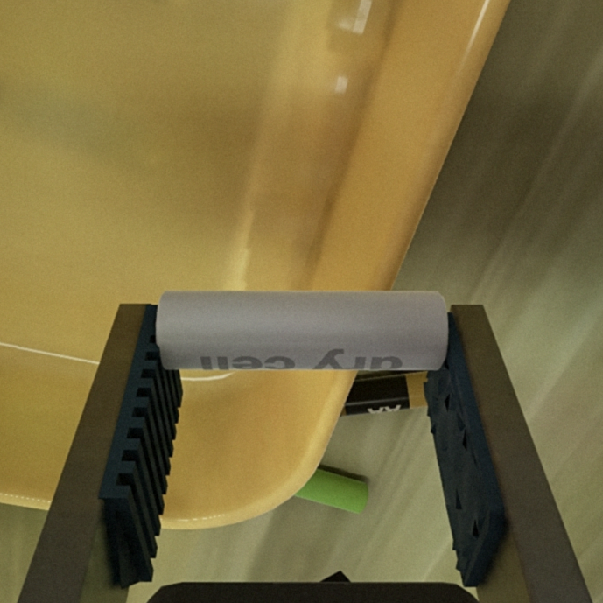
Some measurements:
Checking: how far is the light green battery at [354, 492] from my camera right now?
About 30.2 cm

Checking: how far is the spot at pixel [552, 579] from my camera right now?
About 8.3 cm

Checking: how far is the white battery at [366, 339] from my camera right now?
About 11.3 cm

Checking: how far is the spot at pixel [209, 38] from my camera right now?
About 19.8 cm

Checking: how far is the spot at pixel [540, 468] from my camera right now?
About 9.5 cm

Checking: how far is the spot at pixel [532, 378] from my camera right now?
About 27.8 cm

